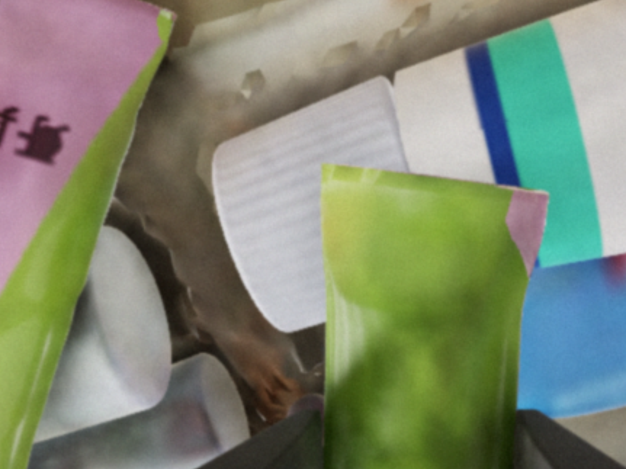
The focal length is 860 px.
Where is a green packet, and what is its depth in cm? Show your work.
Pixel: (389, 376)
Endpoints: (323, 445), (514, 448)
Size in the image = sqrt((514 - 323)^2 + (448 - 445)^2) = 191 px
Actual size: about 2.4 cm
Distance from the camera = focal length * actual size / size in the image = 860 * 2.4 / 191 = 10.8 cm
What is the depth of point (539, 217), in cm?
9.6
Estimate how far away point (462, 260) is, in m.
0.10
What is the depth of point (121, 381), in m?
0.14
